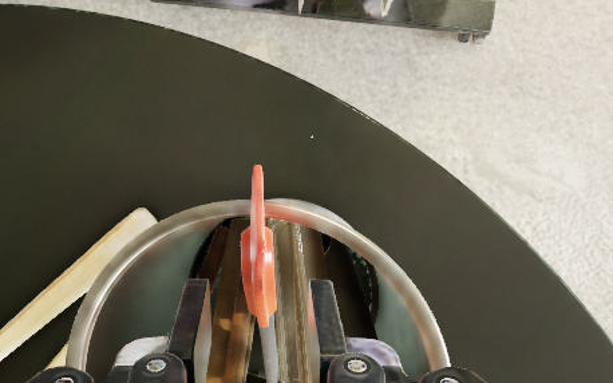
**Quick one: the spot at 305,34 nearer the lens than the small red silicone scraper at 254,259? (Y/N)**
N

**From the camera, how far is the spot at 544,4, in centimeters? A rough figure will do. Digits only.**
108

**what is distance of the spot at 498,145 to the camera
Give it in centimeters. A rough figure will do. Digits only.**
110

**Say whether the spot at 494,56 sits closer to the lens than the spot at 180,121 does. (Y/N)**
N

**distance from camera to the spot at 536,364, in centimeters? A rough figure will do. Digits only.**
35

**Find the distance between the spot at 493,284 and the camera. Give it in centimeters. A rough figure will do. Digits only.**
35

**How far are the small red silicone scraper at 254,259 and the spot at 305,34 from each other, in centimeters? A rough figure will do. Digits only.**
101

